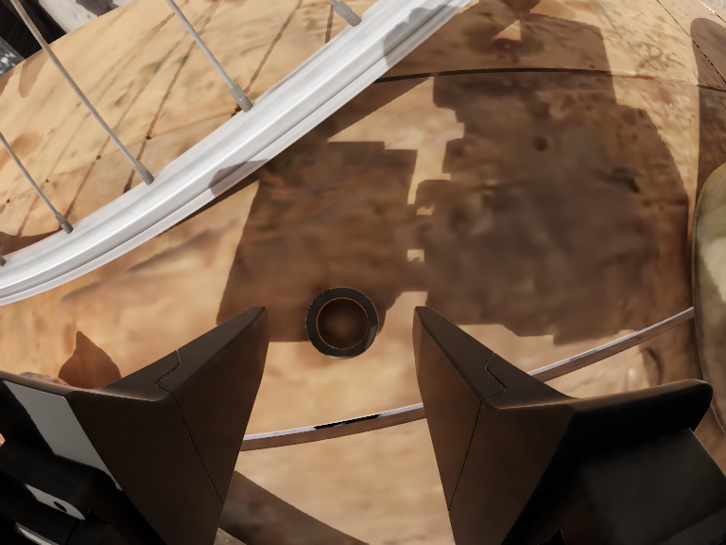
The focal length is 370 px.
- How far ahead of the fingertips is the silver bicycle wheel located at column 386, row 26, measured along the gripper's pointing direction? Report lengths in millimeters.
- ~27 mm
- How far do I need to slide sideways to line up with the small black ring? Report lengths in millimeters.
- left by 10 mm
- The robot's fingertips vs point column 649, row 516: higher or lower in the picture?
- higher
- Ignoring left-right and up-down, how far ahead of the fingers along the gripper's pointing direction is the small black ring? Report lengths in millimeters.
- ~22 mm
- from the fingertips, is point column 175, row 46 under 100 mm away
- no
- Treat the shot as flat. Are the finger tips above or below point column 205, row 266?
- below
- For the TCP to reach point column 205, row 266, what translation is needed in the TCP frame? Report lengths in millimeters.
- left by 57 mm, then up by 3 mm, then forward by 36 mm
